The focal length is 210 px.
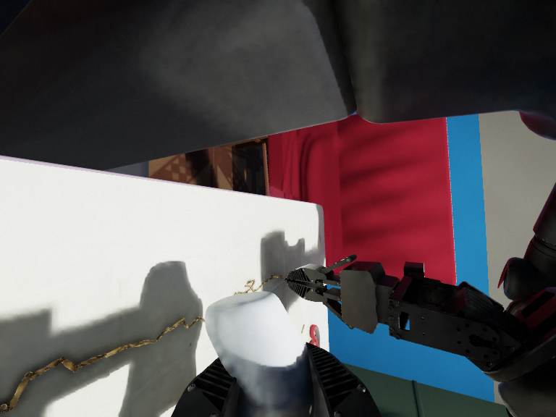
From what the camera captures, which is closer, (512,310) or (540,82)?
(540,82)

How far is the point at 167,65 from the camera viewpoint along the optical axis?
14.5 centimetres

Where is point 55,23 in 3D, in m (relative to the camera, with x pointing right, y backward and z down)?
(-0.190, -0.183, -0.158)

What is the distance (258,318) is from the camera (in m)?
0.124

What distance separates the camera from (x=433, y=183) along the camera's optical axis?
0.841m

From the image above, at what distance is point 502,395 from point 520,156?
169.5 centimetres

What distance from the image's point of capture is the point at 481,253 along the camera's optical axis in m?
1.345

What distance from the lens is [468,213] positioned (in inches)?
54.03

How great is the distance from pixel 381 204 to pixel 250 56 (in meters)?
0.896

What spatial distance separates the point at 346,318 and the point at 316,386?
0.667 feet

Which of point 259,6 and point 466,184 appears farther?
point 466,184

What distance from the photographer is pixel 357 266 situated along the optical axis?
0.307m

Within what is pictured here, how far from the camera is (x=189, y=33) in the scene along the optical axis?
0.414ft

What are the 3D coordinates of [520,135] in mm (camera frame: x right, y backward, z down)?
(1441, -1275, -433)

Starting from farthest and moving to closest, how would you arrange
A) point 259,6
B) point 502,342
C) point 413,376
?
point 413,376
point 502,342
point 259,6

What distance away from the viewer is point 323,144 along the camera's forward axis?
102.2cm

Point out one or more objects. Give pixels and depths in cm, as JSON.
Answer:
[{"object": "white cushion", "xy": [276, 374], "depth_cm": 11.2}, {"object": "gold link chain", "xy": [85, 363], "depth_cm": 13.0}]

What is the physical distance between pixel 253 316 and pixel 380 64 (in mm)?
175
